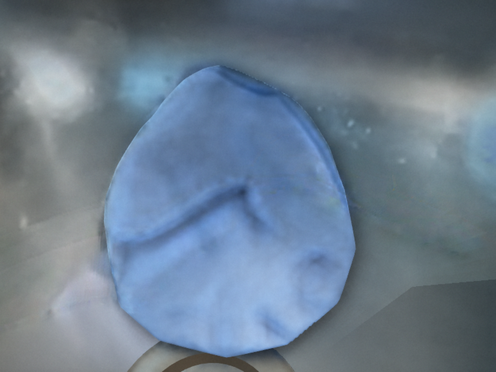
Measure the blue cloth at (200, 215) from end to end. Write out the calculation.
Physical size ≈ 11.0 cm
Edges: (105, 236), (342, 185)
Apparent size = √((342 − 105)² + (236 − 185)²) = 242 px
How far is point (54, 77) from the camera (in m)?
0.244
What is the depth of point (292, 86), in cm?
24.1
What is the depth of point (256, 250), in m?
0.180
